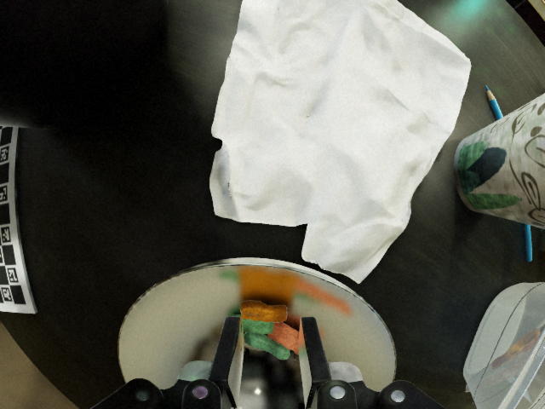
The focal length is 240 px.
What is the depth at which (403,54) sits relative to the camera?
0.12 m

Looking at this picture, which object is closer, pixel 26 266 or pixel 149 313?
pixel 149 313

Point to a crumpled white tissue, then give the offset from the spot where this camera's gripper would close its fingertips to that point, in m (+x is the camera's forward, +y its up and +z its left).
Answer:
[342, 106], offset (0.017, 0.113, -0.039)

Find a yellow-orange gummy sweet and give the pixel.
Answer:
(261,310)

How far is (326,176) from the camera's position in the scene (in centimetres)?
12.0

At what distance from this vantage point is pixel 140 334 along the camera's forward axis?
0.09m

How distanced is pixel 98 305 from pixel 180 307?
90 mm

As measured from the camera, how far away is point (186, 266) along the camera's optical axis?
13.2 cm

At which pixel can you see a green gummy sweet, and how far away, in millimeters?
(260,341), 122 millimeters

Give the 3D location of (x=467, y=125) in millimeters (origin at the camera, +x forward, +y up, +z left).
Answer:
(132, 61, -151)

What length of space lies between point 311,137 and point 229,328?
0.334ft

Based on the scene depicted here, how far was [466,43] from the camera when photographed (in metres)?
0.13

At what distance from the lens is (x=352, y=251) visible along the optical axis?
0.12 meters

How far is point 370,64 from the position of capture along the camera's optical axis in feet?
0.39

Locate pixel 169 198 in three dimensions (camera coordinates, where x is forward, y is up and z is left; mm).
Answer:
(132, 3, 61)

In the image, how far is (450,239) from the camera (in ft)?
0.43

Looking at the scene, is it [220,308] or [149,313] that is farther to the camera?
[220,308]

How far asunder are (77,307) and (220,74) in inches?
8.23

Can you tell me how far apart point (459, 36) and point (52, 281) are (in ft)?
1.41
